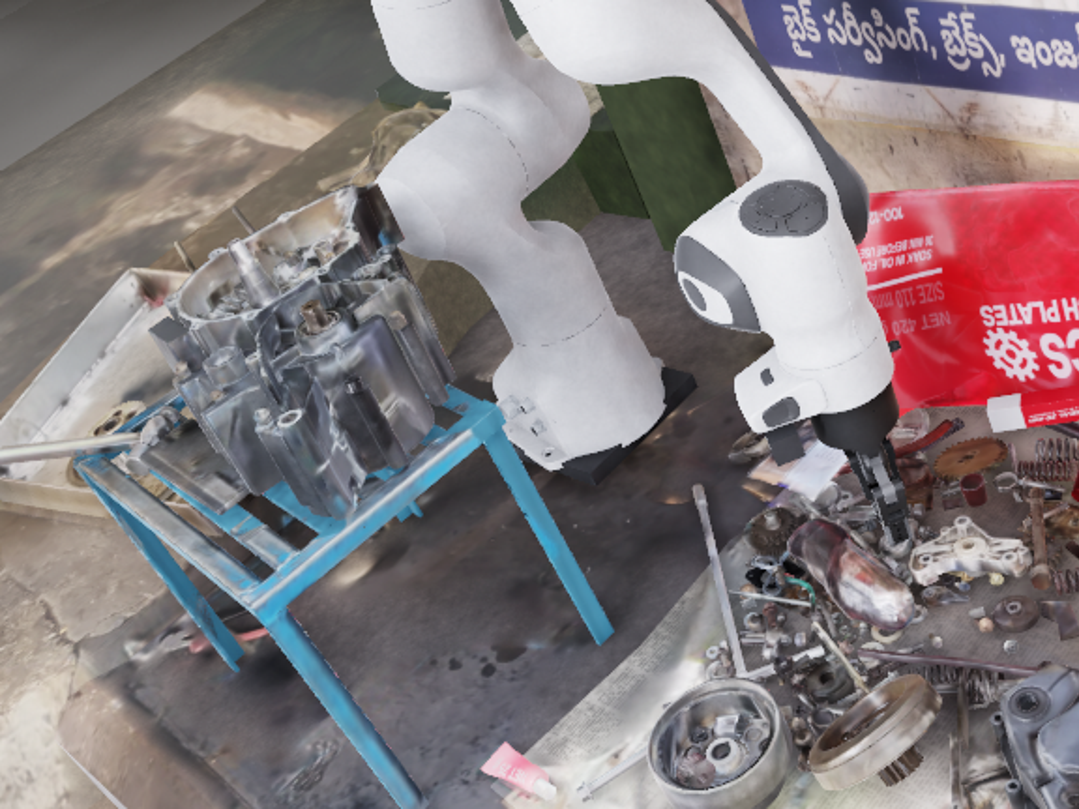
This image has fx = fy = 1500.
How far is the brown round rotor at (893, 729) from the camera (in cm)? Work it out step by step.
Physical size ≈ 11.1 cm
Edges: (821, 784), (940, 695)
Apparent size = √((940 - 821)² + (784 - 695)²) = 149 px
Distance from the camera = focal length × physical size / apparent size = 1500 × 11.1 / 149 = 111.7 cm
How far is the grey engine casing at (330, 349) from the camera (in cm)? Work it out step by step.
Physical size ≈ 23.2 cm
Edges: (155, 341), (445, 355)
Apparent size = √((445 - 155)² + (355 - 341)²) = 290 px
Distance from the camera = focal length × physical size / apparent size = 1500 × 23.2 / 290 = 120.0 cm
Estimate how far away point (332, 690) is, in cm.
119.8
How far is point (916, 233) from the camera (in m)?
1.367
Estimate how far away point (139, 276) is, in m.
2.017
